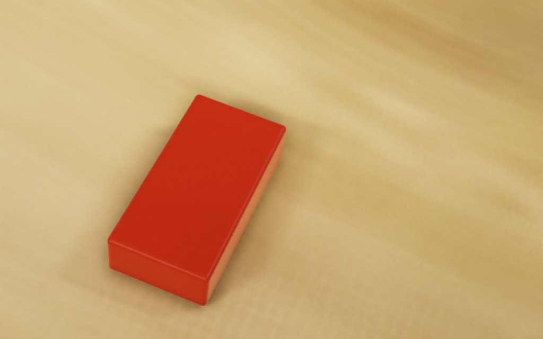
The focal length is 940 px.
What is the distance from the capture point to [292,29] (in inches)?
13.03

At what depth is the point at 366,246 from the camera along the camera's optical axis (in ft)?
0.912

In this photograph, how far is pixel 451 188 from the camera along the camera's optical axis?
29.5 centimetres

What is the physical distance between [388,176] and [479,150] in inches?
1.33

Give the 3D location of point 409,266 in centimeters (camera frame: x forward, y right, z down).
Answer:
(27.5, 4.1, 2.8)

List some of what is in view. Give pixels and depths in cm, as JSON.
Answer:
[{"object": "red rectangular block", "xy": [202, 211], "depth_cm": 26.1}]

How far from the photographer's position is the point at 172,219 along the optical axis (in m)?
0.258

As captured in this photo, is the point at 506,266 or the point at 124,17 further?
the point at 124,17

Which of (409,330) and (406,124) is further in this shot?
(406,124)

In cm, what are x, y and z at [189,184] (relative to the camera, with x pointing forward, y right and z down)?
(26.6, -2.3, 0.4)

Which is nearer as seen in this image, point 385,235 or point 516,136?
point 385,235

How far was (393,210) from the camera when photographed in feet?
0.943

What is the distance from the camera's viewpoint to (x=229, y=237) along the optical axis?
0.842 feet

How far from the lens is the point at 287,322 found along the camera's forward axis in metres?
0.260

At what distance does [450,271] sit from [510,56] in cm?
9.7

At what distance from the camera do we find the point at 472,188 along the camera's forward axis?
29.6 cm

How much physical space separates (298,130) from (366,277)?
0.188 ft

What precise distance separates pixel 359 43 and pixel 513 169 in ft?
0.231
